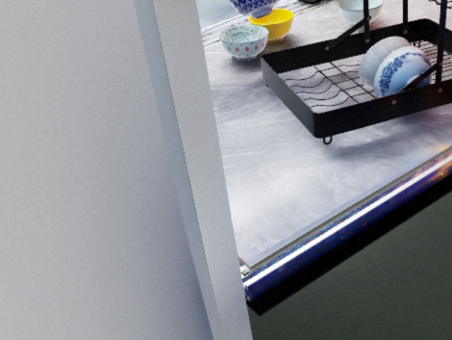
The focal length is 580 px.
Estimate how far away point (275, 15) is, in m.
1.483
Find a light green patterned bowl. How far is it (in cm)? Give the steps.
Position in the image: (249, 42)
Opposite edges: (221, 42), (266, 42)
Size in the image = 266 - 221 = 45 px
True size: about 10.4 cm
Distance = focal length * true size / size in the image = 580 * 10.4 / 45 = 134.0 cm
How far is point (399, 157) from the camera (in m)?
1.000
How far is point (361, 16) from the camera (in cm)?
143.0
